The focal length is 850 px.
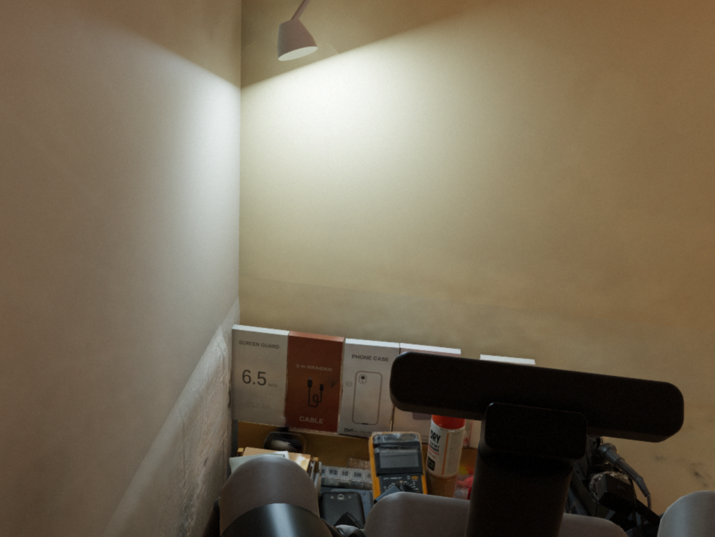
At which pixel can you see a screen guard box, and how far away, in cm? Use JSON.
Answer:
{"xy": [253, 375], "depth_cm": 148.4}

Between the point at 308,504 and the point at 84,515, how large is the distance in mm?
325

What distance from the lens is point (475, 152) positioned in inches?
52.50

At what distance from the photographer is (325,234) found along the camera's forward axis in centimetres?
142.2

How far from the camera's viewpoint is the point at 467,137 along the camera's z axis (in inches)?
52.18

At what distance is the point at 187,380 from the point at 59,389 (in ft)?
1.444

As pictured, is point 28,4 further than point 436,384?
Yes

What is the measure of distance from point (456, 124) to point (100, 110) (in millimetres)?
652

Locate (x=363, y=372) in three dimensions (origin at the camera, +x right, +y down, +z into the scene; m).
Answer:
(0.011, 0.178, 1.454)

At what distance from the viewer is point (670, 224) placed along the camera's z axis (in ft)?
4.404

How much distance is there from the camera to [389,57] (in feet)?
4.233

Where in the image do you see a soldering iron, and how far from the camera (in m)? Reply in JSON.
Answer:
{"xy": [610, 452], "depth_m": 1.340}

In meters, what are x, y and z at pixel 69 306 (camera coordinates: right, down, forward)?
(-0.266, 0.035, 0.788)

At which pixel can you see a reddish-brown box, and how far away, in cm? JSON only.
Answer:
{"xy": [306, 368], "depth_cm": 146.4}

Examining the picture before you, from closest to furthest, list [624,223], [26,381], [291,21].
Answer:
[26,381] < [291,21] < [624,223]

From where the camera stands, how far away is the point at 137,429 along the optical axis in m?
1.024

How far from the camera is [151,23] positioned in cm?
91.6

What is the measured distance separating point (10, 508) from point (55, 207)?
256 mm

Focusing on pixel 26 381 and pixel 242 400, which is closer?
pixel 26 381

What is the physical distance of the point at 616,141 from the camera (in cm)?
130.0
